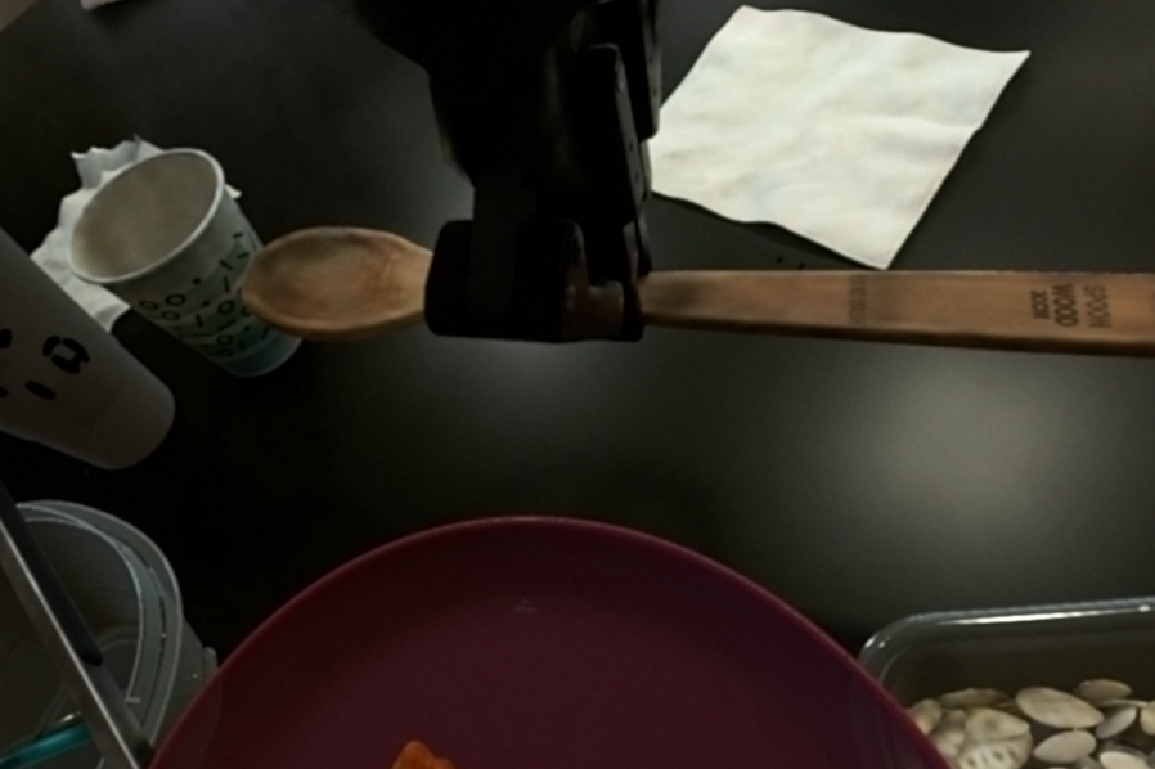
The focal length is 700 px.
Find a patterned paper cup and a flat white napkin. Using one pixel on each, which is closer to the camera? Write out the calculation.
Patterned paper cup: pixel (185, 243), depth ≈ 32.6 cm
Flat white napkin: pixel (750, 147), depth ≈ 40.6 cm
Depths: 32.6 < 40.6
Answer: patterned paper cup
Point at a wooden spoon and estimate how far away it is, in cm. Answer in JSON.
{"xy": [1029, 300], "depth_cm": 18.3}
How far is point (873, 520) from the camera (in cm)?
28.9
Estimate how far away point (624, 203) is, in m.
0.158
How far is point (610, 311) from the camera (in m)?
0.162
